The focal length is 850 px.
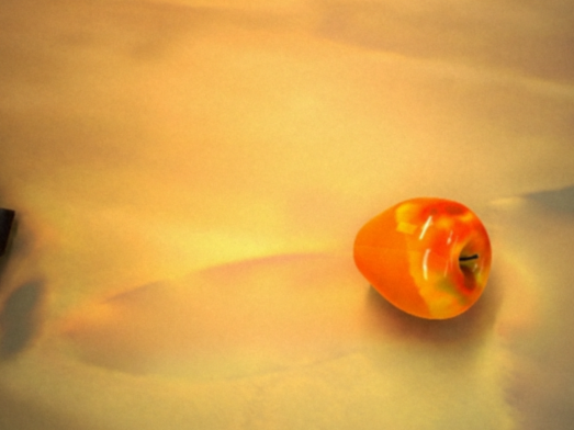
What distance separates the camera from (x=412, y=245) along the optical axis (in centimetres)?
52.2

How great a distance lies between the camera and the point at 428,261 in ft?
1.700

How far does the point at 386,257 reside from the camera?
53.2 centimetres

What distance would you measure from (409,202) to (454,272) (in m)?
0.057

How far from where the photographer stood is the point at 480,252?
1.783 feet

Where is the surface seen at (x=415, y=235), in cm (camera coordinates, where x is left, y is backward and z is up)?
(-8.0, -52.3, -1.3)

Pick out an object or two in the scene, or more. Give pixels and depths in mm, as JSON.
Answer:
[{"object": "orange toy apple", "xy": [429, 237], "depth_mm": 519}]

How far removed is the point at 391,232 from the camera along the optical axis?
534 mm

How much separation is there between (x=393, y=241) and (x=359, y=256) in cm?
3.7

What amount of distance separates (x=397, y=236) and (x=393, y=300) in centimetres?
4.4

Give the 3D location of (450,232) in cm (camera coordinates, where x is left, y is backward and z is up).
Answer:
(-10.1, -52.1, -1.1)

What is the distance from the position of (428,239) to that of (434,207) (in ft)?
0.082

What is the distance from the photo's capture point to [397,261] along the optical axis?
526mm

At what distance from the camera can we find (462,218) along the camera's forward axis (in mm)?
531

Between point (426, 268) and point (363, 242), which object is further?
point (363, 242)

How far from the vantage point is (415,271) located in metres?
0.520
